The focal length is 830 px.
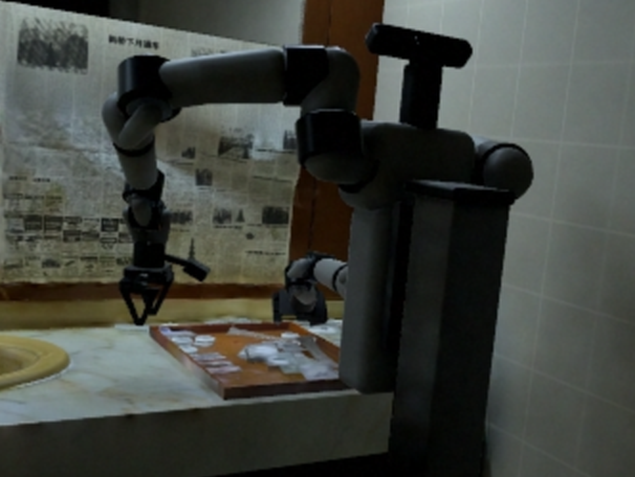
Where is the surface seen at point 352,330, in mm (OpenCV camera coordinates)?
(56, 141, 1277)

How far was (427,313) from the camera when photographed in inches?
45.61

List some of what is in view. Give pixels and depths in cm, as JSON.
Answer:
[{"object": "brown wooden tray", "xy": [245, 387], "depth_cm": 153.0}]

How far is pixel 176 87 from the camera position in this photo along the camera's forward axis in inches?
47.35

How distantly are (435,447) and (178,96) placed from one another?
61.0cm

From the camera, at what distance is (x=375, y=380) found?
125.8 centimetres

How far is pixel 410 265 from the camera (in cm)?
120.0

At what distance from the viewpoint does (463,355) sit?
1.156 m

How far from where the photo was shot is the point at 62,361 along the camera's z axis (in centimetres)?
163.5

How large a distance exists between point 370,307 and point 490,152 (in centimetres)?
30.9

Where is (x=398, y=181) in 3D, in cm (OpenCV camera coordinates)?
(12.2, -8.5, 123.3)

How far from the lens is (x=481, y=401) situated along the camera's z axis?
1182 millimetres

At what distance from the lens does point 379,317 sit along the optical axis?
1245 millimetres
